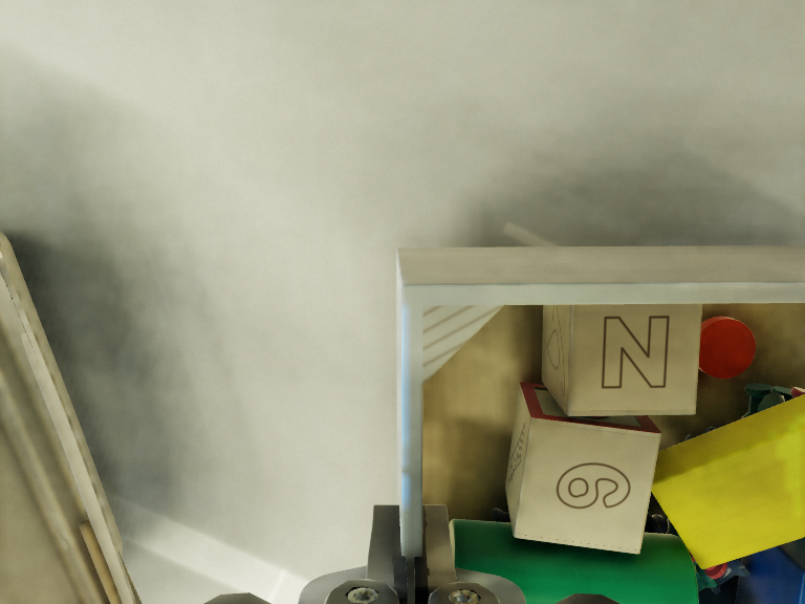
What is the depth gap between the gripper fingertips and the cube @ [548, 487], along the approach direction only? In centimetres, please. Just the number. 0.5
By how much, and which way, is the cube @ [548, 487] off to the side of the gripper? In centimetres, please. Just the number. Use signs: + is right. 3.2
How much should the hand move up or down, in its own frame, to line up with the cube @ [548, 487]? In centimetres, please. Just the number. Count down as positive. -1.2
In camera terms, does the TCP go up or down to point at the red disc @ [733, 358]? up
How should I move, left or right, to get my gripper in line with the red disc @ [733, 358]? right
Would the gripper still be short of the red disc @ [733, 358] after advancing 7.3 centimeters in the direction it points? Yes or no? No
